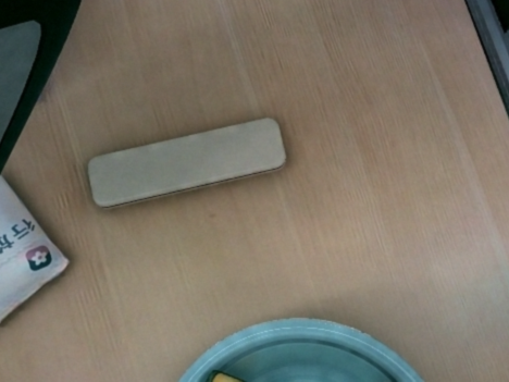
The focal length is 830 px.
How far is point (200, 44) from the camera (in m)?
0.761
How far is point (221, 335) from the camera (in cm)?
71.5
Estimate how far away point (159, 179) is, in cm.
71.9
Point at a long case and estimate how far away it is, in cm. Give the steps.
Location: (135, 176)
Edge pixels: (90, 185), (282, 141)
Size in the image = sqrt((282 - 90)^2 + (185 - 141)^2) = 197 px
Real size: about 17.1 cm
Depth = focal length * real size / size in the image = 830 * 17.1 / 197 = 72.0 cm
